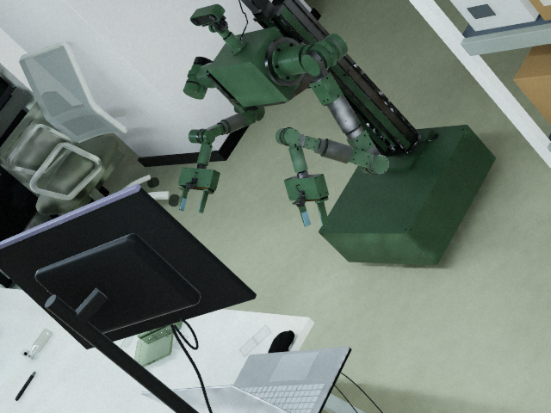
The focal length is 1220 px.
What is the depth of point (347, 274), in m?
4.87
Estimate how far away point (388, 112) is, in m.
4.56
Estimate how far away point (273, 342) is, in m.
3.45
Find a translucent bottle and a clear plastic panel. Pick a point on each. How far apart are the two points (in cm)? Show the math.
Translucent bottle: pixel (38, 346), depth ≈ 446.7 cm
Clear plastic panel: pixel (245, 347), depth ≈ 356.0 cm
Offset in the image plane ≈ 79.1 cm
Depth offset = 446.7 − 356.0 = 90.7 cm
Total distance = √(offset in the image plane² + depth offset²) = √(79.1² + 90.7²) = 120.3 cm
